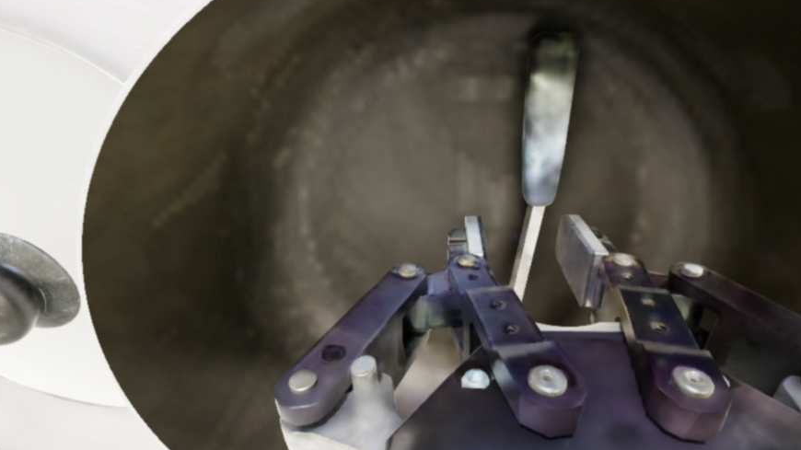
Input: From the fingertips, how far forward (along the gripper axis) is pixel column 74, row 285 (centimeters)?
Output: 1.1 cm
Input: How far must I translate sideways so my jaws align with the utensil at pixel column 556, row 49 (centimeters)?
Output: right: 1.1 cm
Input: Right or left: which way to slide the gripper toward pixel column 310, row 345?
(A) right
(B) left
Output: (B) left
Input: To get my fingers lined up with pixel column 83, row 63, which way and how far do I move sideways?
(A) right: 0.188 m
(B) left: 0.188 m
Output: (B) left: 0.188 m
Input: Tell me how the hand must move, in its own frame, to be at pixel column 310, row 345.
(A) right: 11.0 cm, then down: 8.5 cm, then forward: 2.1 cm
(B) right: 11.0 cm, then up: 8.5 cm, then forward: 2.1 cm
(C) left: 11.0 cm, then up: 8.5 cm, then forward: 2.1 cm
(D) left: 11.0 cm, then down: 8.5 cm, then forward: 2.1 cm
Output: (D) left: 11.0 cm, then down: 8.5 cm, then forward: 2.1 cm
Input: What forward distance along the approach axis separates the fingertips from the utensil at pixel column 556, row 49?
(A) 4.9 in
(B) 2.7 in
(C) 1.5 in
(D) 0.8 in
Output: (D) 0.8 in
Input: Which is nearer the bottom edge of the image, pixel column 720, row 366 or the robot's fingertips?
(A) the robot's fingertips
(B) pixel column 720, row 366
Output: (B) pixel column 720, row 366
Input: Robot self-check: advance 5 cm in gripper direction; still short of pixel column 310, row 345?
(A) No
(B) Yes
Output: (A) No
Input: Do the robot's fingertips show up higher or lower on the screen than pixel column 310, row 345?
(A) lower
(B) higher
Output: (B) higher
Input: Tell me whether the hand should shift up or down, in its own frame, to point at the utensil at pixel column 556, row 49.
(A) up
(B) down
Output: (A) up
